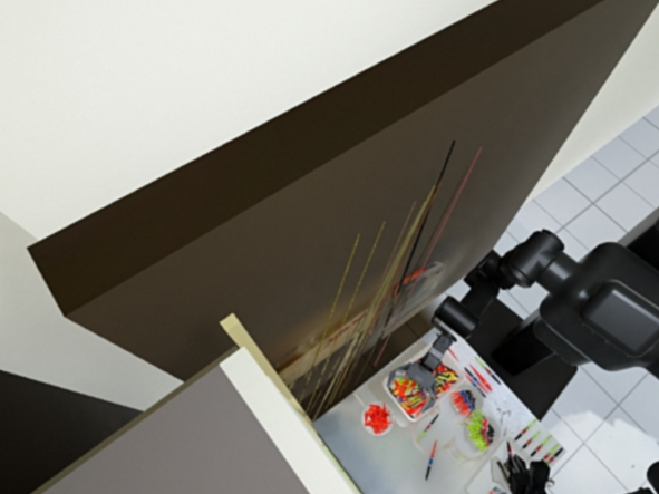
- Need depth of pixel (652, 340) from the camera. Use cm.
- 78.8 centimeters
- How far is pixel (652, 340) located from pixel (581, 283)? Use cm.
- 19.1 centimeters
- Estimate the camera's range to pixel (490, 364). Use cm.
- 193.4 centimeters
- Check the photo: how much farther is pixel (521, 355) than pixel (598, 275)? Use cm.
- 78.0 centimeters
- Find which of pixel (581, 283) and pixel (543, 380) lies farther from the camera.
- pixel (543, 380)
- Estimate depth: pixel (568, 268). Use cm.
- 97.1 centimeters
